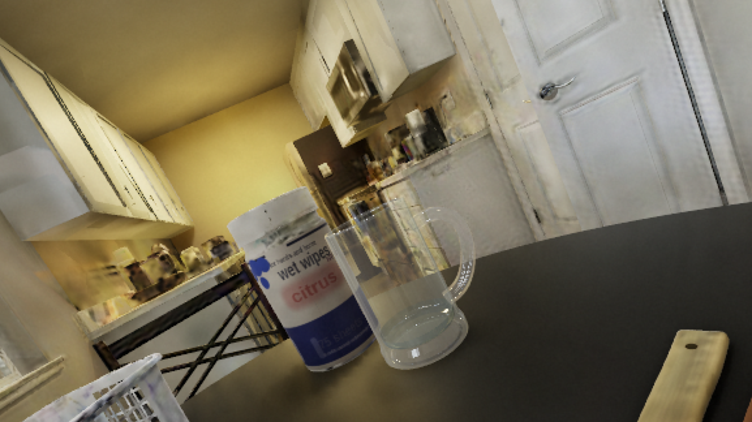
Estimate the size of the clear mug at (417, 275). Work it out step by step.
Physical size: about 15.0 cm
Edge pixels: (383, 204), (454, 349)
Size in the image = sqrt((454 - 383)^2 + (349 - 204)^2) = 161 px
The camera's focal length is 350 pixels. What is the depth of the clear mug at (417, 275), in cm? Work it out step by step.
Distance from the camera = focal length * physical size / size in the image = 350 * 15.0 / 161 = 32.6 cm
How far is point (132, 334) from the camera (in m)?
0.913
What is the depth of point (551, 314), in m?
0.309
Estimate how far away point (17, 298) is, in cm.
134.4
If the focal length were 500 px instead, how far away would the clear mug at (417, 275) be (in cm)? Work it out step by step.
Distance from the camera = focal length * physical size / size in the image = 500 * 15.0 / 161 = 46.6 cm
